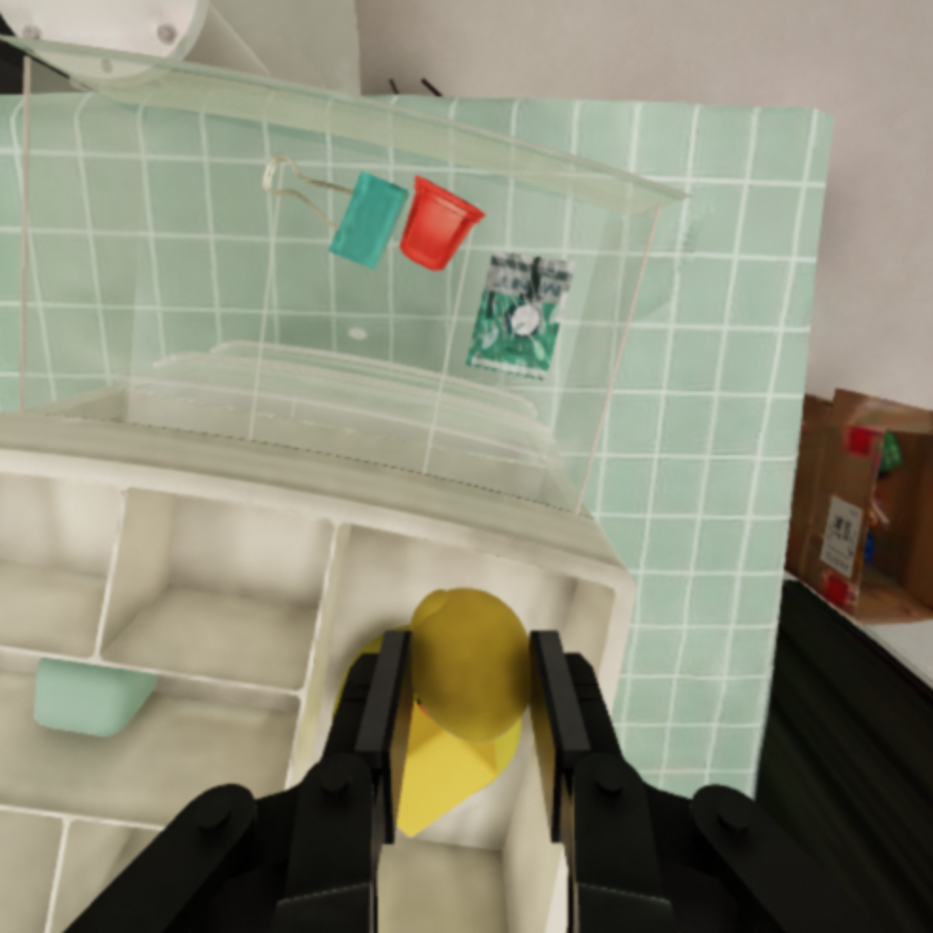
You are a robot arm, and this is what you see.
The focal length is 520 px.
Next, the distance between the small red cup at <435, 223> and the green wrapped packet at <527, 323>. 2.2in
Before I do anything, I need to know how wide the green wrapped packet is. 1.4in
